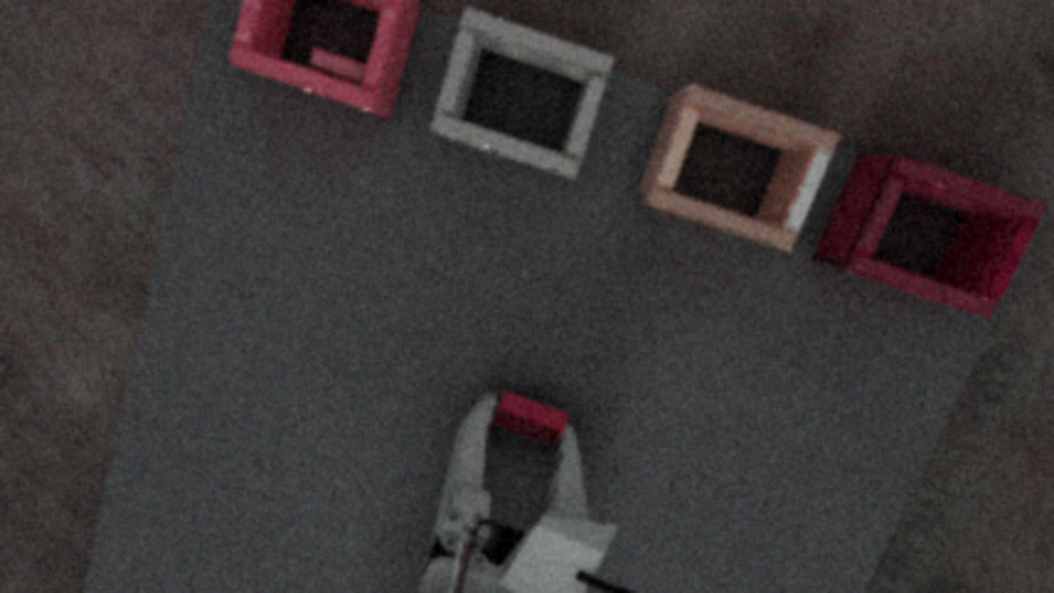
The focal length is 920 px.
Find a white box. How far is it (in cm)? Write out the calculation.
Position in the image: (582, 67)
Edge pixels: (448, 69), (595, 118)
Apparent span = sqrt((595 - 448)**2 + (118 - 69)**2) = 155 px
Real span ~ 6.1 cm
Distance from the camera = focal length * real span / apparent span = 920 * 6.1 / 155 = 36.2 cm
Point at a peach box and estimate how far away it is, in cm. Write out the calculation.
Position in the image: (801, 161)
Edge pixels: (657, 139), (815, 193)
Apparent span = sqrt((815 - 657)**2 + (193 - 139)**2) = 167 px
Real span ~ 6.7 cm
Distance from the camera = focal length * real span / apparent span = 920 * 6.7 / 167 = 36.9 cm
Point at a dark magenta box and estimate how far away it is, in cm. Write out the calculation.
Position in the image: (976, 254)
Edge pixels: (837, 201), (1019, 261)
Apparent span = sqrt((1019 - 837)**2 + (261 - 201)**2) = 192 px
Real span ~ 7.6 cm
Distance from the camera = focal length * real span / apparent span = 920 * 7.6 / 192 = 36.4 cm
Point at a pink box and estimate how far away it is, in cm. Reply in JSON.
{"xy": [274, 8], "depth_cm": 38.0}
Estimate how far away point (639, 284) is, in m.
0.43
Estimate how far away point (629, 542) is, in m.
0.46
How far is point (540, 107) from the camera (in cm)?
41.0
